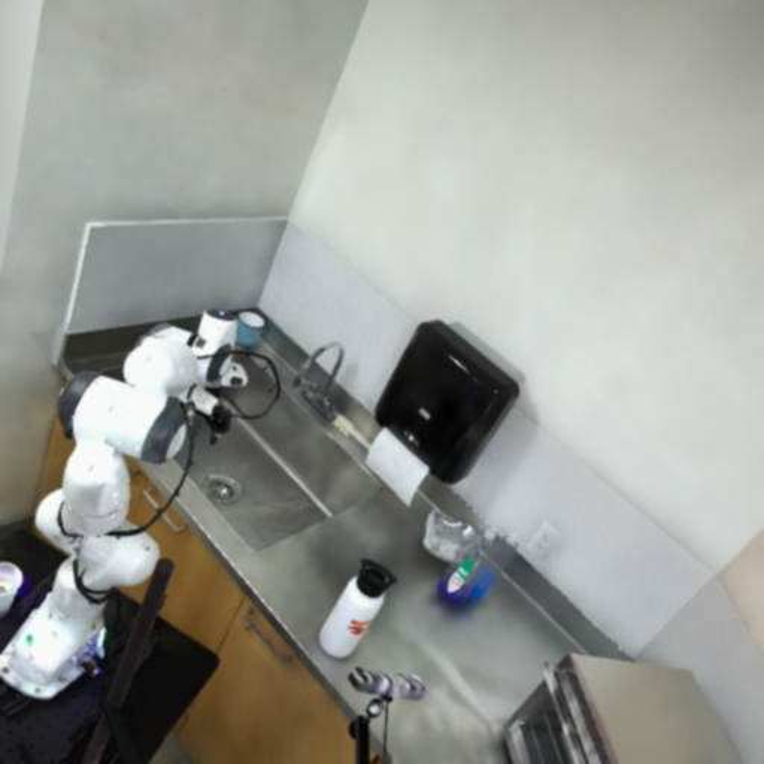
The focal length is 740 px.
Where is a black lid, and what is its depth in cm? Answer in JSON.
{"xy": [378, 573], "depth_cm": 171.7}
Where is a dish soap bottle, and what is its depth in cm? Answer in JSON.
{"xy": [454, 593], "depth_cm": 205.4}
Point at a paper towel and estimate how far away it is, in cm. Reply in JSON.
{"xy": [400, 469], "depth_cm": 218.7}
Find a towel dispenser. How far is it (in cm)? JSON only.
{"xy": [451, 424], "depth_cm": 205.0}
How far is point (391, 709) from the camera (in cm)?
173.1
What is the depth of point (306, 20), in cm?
207.7
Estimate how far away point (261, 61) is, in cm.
206.1
